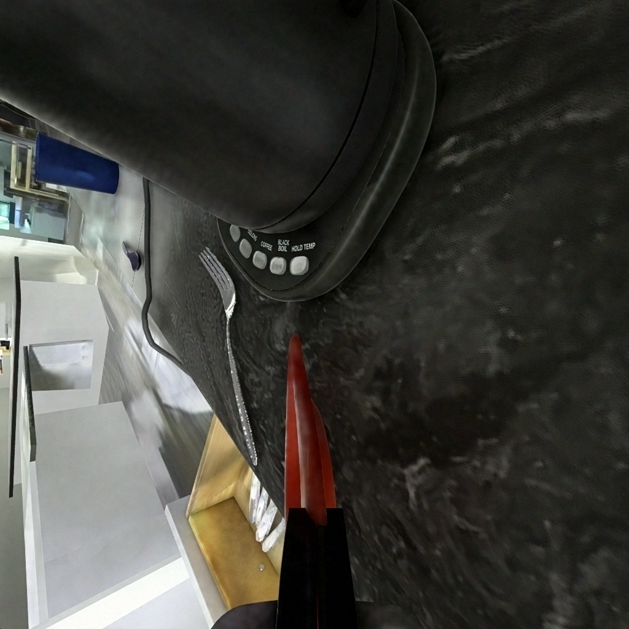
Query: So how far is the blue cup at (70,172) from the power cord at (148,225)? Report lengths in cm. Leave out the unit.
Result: 22.5
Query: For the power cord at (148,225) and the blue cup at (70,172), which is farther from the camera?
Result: blue cup
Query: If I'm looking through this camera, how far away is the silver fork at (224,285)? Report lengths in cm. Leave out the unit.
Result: 30.1
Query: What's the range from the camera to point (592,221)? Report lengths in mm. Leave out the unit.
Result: 117
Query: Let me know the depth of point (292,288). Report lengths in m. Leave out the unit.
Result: 0.195
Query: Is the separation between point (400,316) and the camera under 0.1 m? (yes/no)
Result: No
